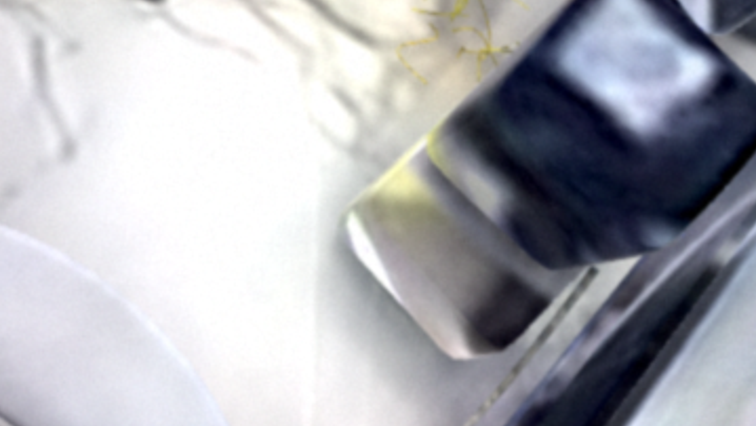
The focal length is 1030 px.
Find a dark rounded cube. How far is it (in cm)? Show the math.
Pixel: (594, 176)
Edges: (505, 232), (704, 34)
Size in the image = √((704 - 505)² + (232 - 34)²) = 281 px
Physical size ≈ 7.0 cm
Distance from the camera = focal length · physical size / size in the image = 1030 · 7.0 / 281 = 25.7 cm
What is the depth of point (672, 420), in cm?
25.0
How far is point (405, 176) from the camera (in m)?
0.282
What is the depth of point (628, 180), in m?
0.244
